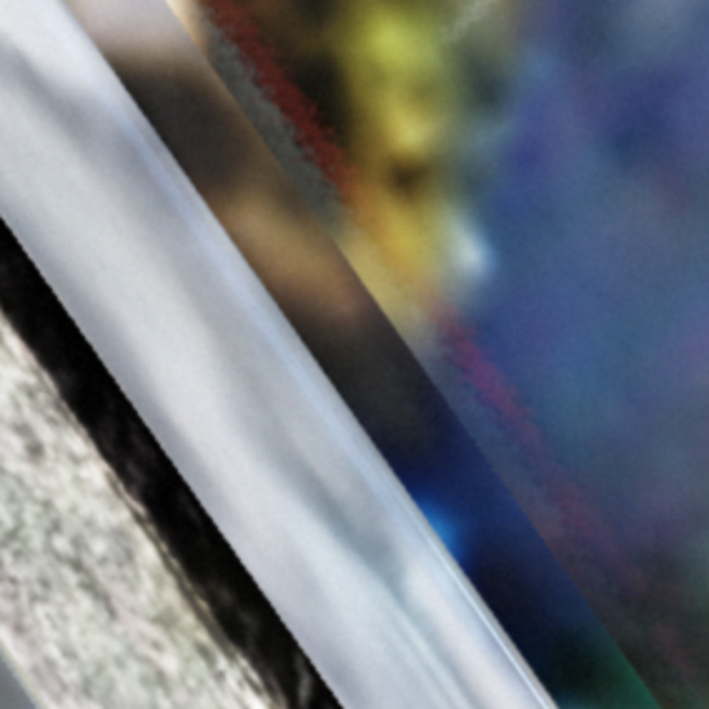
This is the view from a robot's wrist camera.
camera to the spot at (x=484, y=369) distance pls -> Around 30.9 centimeters
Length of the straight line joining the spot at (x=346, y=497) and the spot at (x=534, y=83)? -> Around 12.3 centimeters
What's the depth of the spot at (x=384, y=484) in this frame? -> Around 33.7 centimeters
